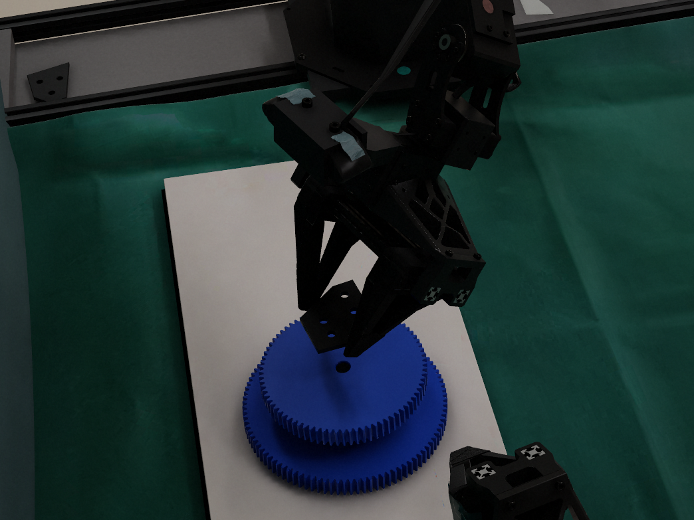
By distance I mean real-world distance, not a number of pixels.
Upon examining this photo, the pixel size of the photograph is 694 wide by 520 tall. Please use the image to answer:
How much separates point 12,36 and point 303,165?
2.122 ft

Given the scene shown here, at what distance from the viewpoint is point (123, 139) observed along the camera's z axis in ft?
4.382

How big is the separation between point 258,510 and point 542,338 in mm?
274

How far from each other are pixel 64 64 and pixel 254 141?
0.760ft

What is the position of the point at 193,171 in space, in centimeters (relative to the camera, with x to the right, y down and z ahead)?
(-13.7, -7.9, 130.6)

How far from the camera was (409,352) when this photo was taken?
41.55 inches

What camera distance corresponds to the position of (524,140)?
132.2 centimetres

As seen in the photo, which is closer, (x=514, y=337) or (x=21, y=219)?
(x=514, y=337)

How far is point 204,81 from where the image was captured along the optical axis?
4.543 ft

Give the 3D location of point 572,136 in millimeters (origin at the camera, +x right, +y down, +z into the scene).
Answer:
(203, -112, 1324)

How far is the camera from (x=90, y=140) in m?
1.334

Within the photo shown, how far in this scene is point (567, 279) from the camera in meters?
1.196

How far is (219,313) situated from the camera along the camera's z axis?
1.160 meters

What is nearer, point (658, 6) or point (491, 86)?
point (491, 86)

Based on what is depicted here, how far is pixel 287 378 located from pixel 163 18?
56.7cm

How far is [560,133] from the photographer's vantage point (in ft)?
4.356
